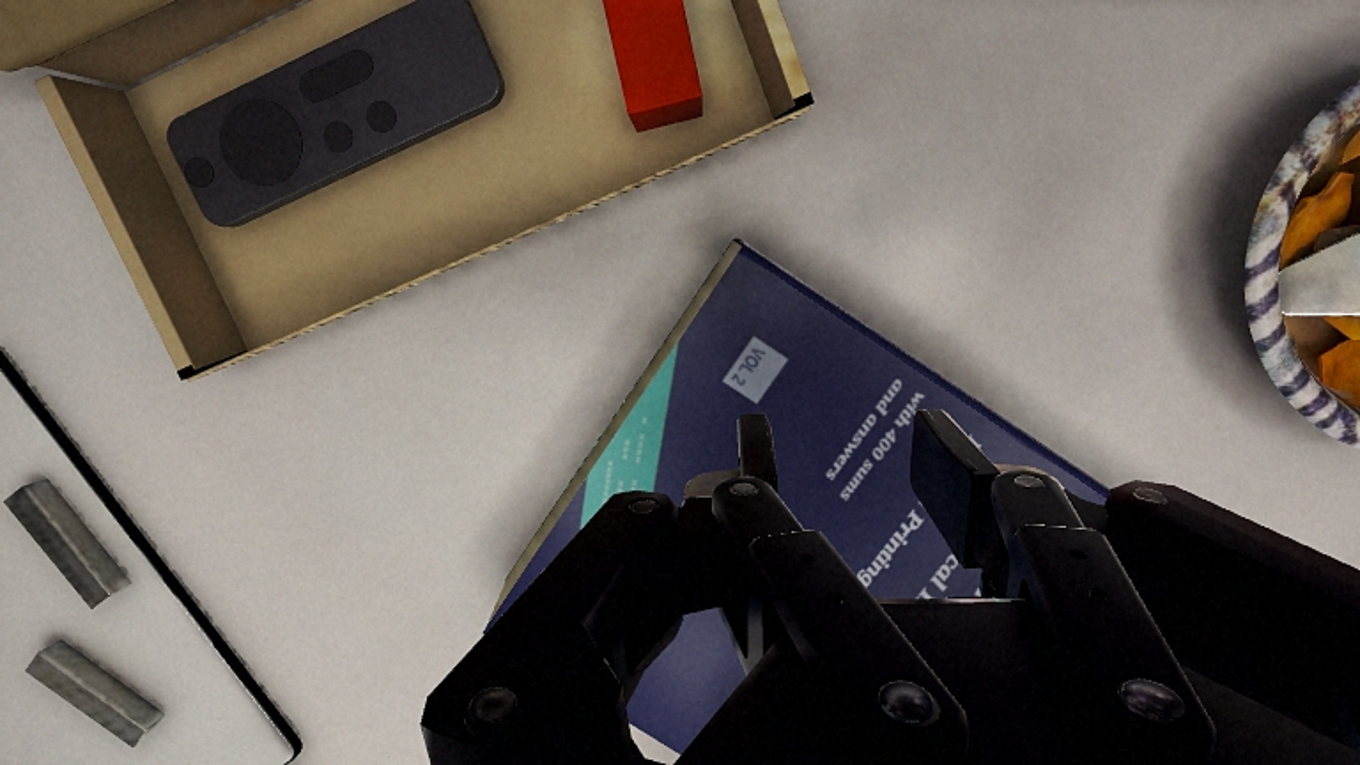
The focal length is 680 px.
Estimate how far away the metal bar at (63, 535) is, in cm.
28.7
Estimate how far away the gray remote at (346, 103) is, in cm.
28.1
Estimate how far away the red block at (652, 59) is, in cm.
24.2
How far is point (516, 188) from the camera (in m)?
0.282
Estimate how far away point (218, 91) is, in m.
0.281
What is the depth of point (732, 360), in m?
0.251
